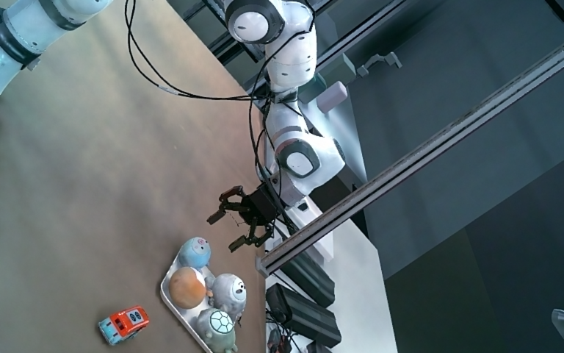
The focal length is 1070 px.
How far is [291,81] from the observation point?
90.14 inches

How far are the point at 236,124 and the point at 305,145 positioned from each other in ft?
4.40

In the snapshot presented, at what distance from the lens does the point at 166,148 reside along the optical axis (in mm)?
3008

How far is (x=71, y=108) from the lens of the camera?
262.5 cm

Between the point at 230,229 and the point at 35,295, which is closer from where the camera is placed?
the point at 35,295

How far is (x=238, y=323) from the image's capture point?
2.61m

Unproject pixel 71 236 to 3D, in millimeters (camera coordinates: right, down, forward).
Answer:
(-435, 124, 2222)

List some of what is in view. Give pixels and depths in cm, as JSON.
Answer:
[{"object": "light blue plush toy", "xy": [196, 258], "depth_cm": 256.7}, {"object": "grey plush toy", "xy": [236, 301], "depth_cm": 259.1}, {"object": "turtle plush toy", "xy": [219, 323], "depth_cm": 241.0}, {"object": "round plush toy", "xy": [181, 293], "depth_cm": 239.8}]

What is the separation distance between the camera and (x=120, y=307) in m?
2.21

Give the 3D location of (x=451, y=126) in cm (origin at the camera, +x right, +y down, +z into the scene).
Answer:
(45.6, -13.6, 289.5)

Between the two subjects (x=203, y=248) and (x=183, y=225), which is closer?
(x=203, y=248)

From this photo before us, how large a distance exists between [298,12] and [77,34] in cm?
96.0

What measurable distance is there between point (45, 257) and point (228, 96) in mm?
1868

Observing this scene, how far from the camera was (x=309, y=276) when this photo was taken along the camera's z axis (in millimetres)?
3275

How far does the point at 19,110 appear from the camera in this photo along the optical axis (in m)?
2.38

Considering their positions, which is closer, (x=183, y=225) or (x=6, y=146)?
(x=6, y=146)

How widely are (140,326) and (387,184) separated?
40.75 inches

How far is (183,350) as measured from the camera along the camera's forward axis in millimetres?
2336
